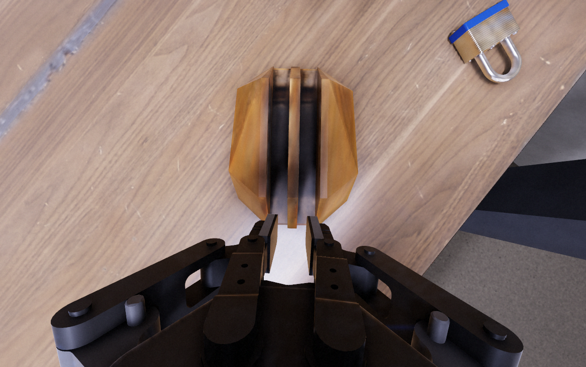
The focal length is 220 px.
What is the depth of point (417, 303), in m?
0.077
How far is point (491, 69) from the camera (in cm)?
23.8
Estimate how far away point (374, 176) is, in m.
0.249
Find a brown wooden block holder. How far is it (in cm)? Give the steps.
Pixel: (307, 160)
Edges: (292, 228), (295, 66)
Size in the image = sqrt((295 - 292)**2 + (228 - 66)**2) = 162 px
Actual size ~ 16.6 cm
Distance from the camera = focal length * actual size / size in the image = 220 * 16.6 / 162 = 22.5 cm
